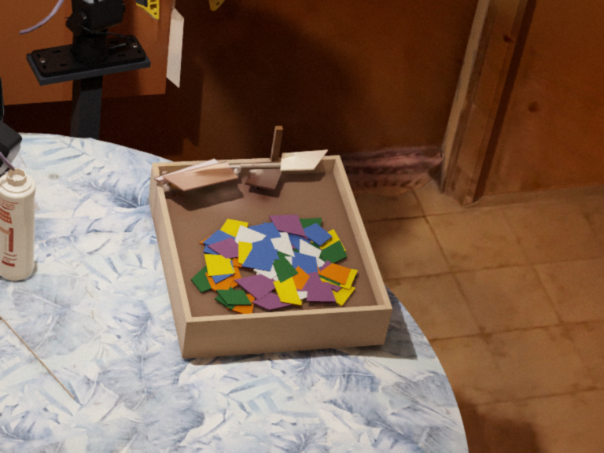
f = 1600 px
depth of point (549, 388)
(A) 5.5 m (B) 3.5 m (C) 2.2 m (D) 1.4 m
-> (B) 3.5 m
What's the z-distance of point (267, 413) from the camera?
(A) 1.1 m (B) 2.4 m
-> (B) 2.4 m
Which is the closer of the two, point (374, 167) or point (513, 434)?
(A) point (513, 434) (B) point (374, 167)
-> (A) point (513, 434)
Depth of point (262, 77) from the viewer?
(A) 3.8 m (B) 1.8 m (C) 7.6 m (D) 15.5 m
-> (A) 3.8 m
